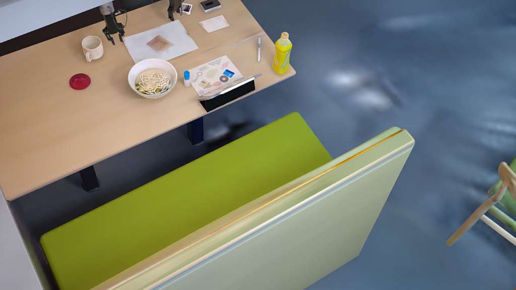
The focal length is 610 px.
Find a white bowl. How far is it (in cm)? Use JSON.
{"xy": [160, 72], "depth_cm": 262.3}
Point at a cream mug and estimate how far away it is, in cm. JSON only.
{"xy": [94, 50], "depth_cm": 266.2}
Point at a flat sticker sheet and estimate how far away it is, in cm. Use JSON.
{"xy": [207, 83], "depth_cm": 268.7}
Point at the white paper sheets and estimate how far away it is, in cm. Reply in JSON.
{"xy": [172, 32], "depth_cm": 284.1}
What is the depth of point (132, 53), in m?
2.756
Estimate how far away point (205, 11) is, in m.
2.917
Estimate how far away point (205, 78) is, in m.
2.700
